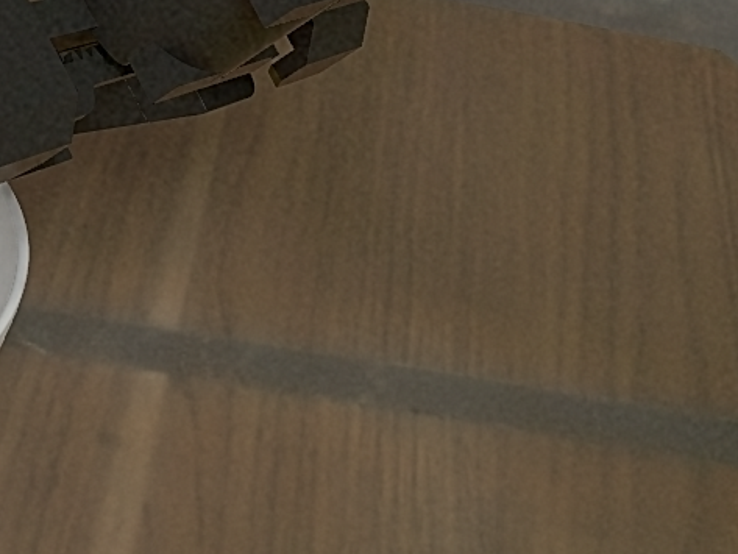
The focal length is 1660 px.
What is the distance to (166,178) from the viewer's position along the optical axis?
1.924 feet

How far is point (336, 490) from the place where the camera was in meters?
0.502

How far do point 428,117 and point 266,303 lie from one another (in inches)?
4.87

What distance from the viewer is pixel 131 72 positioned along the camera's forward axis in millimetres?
426

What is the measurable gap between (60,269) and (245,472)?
0.100m

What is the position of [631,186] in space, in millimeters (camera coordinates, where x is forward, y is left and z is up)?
(628, -98, 34)

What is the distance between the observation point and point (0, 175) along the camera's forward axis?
38.3 centimetres

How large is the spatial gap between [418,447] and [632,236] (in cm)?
13.7

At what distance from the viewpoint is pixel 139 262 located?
0.555 m

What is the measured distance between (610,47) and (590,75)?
0.94 inches

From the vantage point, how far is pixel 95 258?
55.3 cm

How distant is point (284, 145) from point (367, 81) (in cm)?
5.5

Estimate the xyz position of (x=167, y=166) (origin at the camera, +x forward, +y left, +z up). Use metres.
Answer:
(0.591, 0.072, 0.040)

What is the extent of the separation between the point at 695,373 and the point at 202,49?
23.1cm

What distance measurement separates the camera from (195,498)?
491 mm

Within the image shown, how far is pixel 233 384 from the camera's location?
52.4 cm

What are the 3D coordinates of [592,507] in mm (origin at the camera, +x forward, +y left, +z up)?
(516, -67, -70)

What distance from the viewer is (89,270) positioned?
21.57 inches
